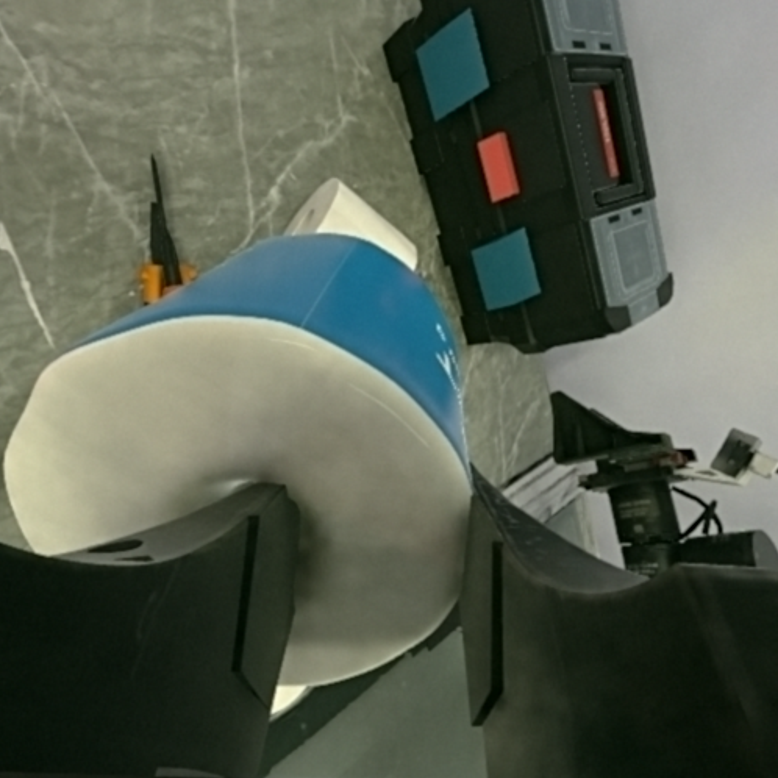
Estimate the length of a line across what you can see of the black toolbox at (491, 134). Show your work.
Real span ≈ 26.5 cm
Edge pixels: (410, 149), (640, 108)
Span in the image = √((640 - 410)² + (149 - 108)²) = 234 px
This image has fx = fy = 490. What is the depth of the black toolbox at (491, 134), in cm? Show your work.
Depth = focal length × real span / span in the image = 490 × 26.5 / 234 = 55.5 cm
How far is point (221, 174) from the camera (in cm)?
47.0
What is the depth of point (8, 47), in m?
0.374
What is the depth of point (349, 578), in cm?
11.9
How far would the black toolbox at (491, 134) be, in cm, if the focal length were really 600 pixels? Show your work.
Depth = focal length × real span / span in the image = 600 × 26.5 / 234 = 67.9 cm
